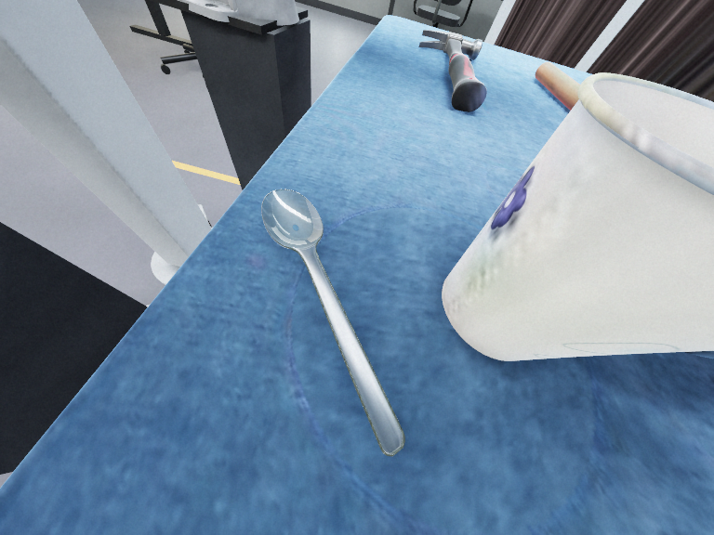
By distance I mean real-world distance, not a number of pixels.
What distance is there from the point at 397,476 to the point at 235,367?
0.068m

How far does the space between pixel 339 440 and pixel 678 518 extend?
0.128 m

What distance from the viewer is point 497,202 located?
168 mm

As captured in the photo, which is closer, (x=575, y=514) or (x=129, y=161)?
(x=575, y=514)

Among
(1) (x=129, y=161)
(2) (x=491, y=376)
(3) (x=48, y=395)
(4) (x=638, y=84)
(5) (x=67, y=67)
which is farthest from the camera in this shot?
(1) (x=129, y=161)

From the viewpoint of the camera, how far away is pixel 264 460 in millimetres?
69

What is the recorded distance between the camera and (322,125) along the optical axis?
0.186m

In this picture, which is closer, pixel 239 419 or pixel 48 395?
pixel 239 419

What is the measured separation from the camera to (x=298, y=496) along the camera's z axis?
6.6cm

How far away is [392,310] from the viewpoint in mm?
104

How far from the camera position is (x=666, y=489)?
0.271 ft

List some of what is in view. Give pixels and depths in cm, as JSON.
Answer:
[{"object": "metal spoon", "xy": [296, 210], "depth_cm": 12.5}, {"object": "wooden rolling pin", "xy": [548, 72], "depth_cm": 37.3}]

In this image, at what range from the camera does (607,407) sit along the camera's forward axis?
96mm

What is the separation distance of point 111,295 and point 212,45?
0.391 m

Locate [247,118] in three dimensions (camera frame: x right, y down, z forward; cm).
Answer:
(-20.8, -28.4, 40.6)

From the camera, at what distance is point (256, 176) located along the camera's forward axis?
140 millimetres

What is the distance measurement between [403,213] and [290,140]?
0.348 feet

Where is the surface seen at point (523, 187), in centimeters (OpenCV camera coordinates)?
(4.8, -2.3, 6.2)
